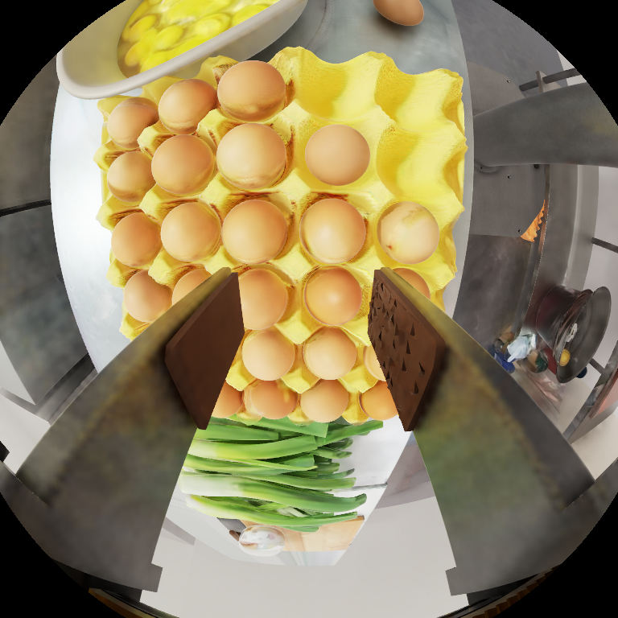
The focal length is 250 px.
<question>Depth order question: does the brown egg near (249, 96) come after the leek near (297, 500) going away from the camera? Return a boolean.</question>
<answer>false</answer>
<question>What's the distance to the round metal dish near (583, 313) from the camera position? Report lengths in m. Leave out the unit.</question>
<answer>0.679</answer>
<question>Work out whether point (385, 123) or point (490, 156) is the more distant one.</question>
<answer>point (490, 156)</answer>
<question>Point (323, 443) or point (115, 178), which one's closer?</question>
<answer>point (115, 178)</answer>
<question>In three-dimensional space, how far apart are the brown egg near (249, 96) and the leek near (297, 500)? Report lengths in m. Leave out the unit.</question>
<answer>0.369</answer>
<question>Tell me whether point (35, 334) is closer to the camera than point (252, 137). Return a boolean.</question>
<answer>false</answer>
